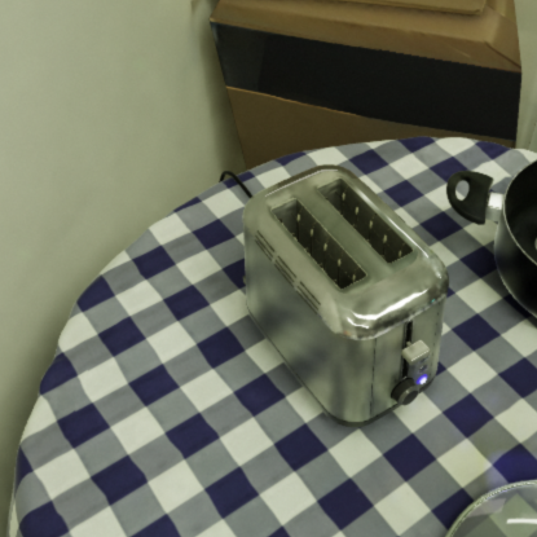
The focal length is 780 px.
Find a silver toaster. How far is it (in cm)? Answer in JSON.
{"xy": [329, 304], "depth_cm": 73.8}
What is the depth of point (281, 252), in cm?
78.0
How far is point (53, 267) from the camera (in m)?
1.071
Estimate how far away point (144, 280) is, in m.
0.986
